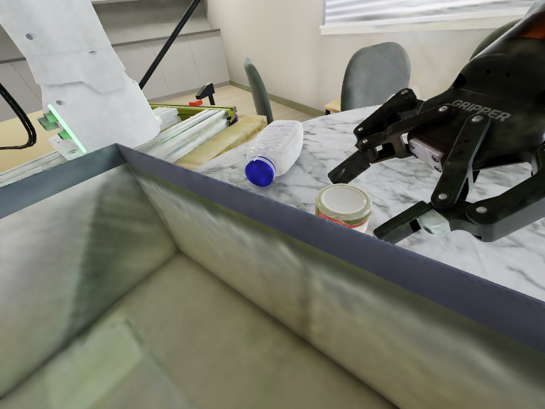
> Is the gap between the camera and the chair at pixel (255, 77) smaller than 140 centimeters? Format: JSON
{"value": true}
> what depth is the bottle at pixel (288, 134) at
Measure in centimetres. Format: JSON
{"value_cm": 30.1}
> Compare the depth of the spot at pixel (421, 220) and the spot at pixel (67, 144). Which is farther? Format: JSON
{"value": "spot at pixel (67, 144)"}
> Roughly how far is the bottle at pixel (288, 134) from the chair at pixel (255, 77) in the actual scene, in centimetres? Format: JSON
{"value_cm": 52.1}
